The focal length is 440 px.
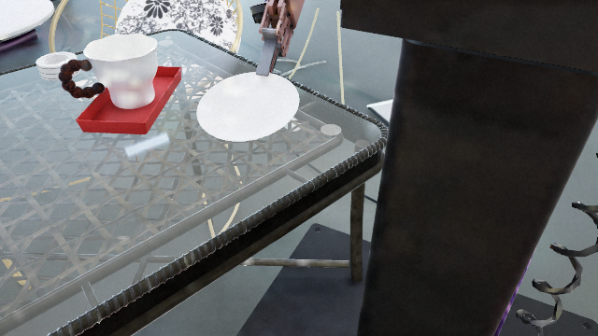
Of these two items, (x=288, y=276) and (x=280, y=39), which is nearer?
(x=280, y=39)

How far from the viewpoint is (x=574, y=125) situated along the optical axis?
0.961 feet

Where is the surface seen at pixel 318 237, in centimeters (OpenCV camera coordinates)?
(4.2, 15.1, 95.2)

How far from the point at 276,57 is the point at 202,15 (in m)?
0.720

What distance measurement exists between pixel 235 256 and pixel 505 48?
38.4cm

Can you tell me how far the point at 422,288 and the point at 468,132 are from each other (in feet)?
0.611

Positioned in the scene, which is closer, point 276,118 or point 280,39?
point 276,118

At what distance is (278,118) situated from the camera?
63.8 cm

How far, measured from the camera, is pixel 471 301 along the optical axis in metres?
0.420

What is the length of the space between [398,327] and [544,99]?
0.998 feet

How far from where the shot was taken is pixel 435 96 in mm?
326

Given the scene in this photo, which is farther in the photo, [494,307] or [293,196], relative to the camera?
[293,196]

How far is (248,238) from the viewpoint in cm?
52.0

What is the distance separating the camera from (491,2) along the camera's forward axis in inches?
8.21

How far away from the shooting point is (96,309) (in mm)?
406

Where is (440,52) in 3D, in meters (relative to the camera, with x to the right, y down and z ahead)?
(0.099, -0.081, 0.307)

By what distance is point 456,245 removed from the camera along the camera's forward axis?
1.286 feet
